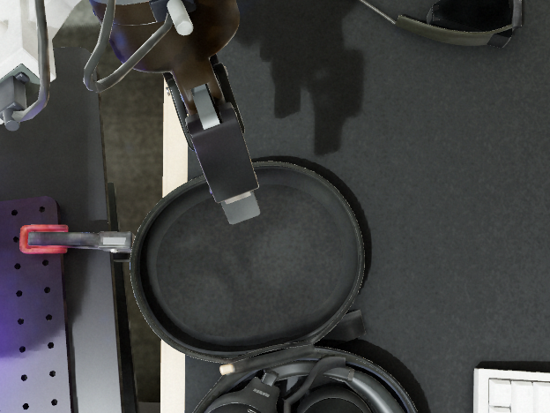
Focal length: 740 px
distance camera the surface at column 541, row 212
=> 0.709 metres.
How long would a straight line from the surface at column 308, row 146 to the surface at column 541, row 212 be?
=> 0.234 metres.
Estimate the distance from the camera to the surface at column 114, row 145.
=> 1.472 metres.
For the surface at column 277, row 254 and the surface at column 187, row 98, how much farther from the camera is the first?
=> 0.269 metres.
